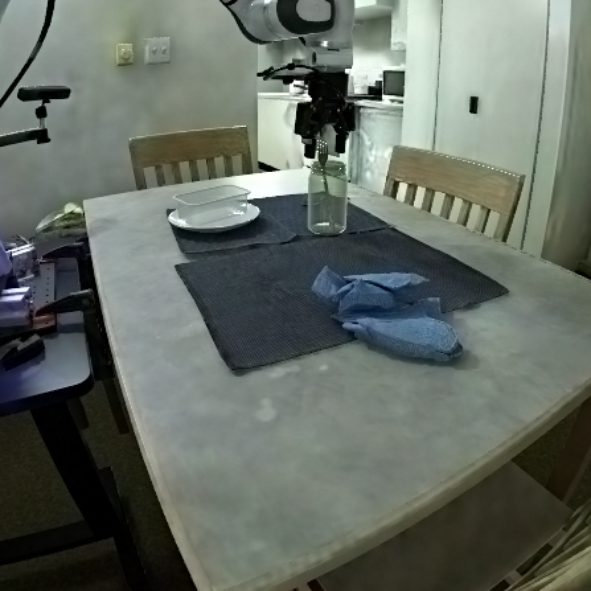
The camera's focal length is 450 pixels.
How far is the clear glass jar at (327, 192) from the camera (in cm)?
92.4
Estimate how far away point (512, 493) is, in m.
0.667
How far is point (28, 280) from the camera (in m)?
0.680
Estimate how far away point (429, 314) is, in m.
0.600
